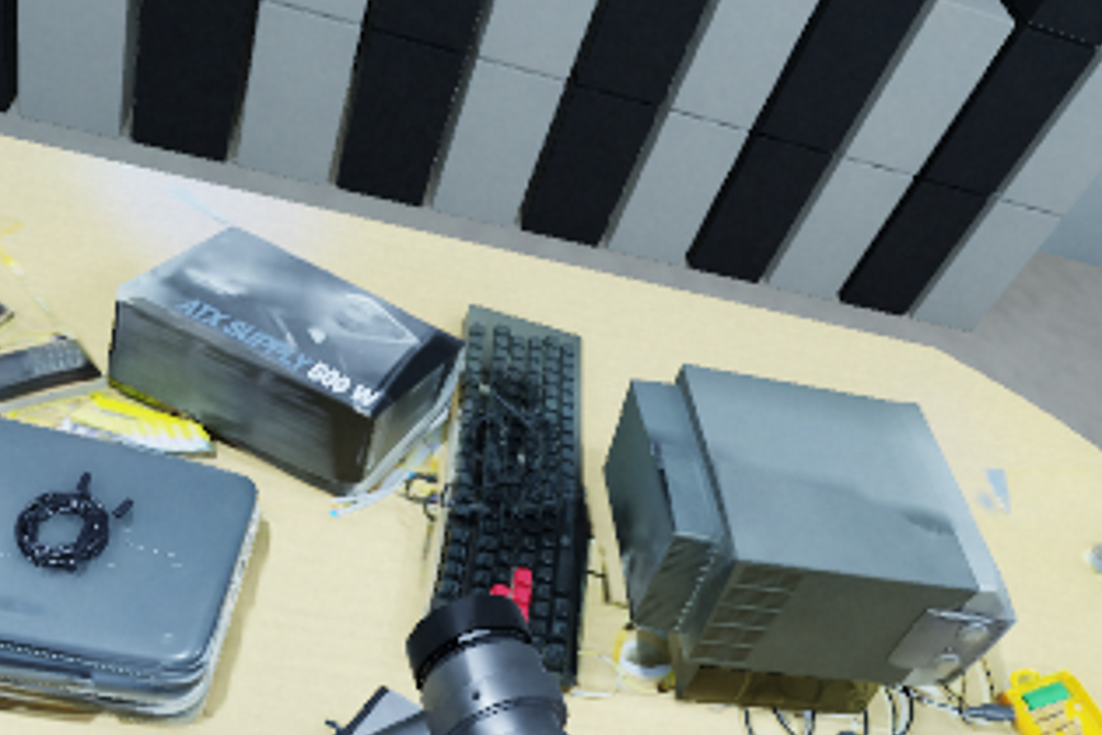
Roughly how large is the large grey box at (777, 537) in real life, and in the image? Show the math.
Physical size ~ 31.7 cm
Opposite edges: (622, 567), (964, 502)
Size in pixels = sqrt((964 - 622)**2 + (567 - 502)**2) = 348 px
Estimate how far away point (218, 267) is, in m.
1.010
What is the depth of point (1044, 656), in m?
1.189
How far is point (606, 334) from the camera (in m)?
1.308
